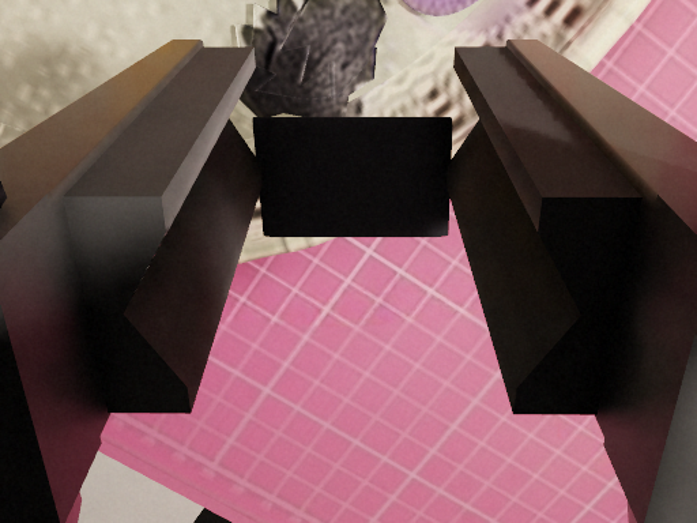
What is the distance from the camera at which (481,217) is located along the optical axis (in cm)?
8.8

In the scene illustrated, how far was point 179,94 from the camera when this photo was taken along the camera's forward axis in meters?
0.080

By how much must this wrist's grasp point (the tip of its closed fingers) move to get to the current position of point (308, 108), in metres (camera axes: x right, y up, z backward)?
(-0.010, 0.014, -0.058)

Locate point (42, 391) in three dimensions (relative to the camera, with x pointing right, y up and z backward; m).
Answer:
(-0.022, -0.009, -0.051)

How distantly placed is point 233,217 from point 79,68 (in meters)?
0.097

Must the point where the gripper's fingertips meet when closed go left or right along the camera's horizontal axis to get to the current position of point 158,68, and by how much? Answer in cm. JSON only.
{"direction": "left", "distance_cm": 2.4}

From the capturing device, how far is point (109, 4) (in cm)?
16.0

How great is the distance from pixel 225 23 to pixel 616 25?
0.084 meters

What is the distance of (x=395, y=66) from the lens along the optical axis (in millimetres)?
164

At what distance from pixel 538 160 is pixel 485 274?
21 mm

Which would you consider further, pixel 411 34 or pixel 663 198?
pixel 411 34

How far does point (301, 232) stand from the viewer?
114 millimetres

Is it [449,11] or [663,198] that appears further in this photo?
[449,11]

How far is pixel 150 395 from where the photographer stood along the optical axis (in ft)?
0.207

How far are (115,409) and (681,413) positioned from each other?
46mm

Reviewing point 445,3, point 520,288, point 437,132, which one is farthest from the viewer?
point 445,3

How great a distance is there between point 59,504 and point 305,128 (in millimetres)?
69

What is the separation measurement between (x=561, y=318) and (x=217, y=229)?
1.65 inches

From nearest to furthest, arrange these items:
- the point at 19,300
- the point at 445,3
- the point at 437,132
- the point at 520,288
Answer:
the point at 19,300, the point at 520,288, the point at 437,132, the point at 445,3

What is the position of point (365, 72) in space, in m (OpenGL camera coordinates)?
(0.004, 0.043, -0.162)

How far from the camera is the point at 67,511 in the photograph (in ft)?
0.181

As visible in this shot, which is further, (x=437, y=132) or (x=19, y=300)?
(x=437, y=132)

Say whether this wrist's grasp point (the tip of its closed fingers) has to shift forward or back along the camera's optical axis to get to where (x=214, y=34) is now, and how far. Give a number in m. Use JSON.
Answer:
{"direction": "forward", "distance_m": 0.055}

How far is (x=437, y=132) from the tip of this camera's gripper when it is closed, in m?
0.013

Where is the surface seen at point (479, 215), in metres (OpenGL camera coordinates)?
(0.016, 0.006, -0.089)

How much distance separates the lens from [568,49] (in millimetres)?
145

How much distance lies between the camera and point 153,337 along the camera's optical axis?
2.42 inches
